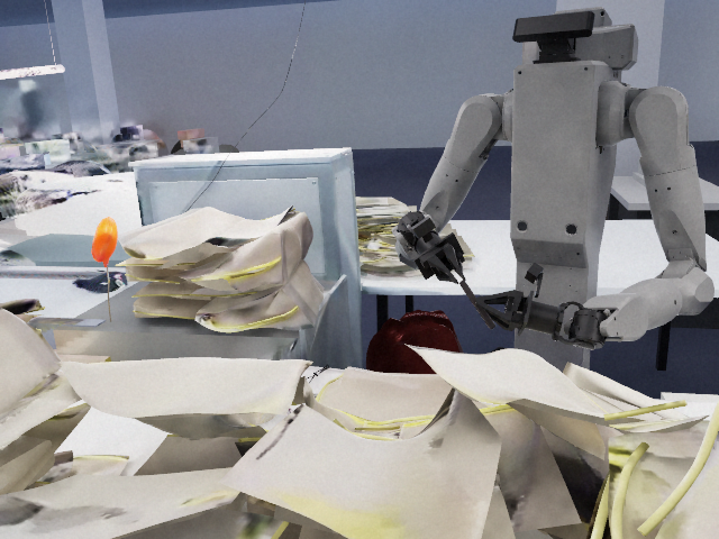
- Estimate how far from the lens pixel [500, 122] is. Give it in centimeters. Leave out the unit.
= 162.3
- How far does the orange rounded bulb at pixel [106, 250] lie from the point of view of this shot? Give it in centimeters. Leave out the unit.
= 146.2
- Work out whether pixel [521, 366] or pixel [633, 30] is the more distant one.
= pixel [633, 30]
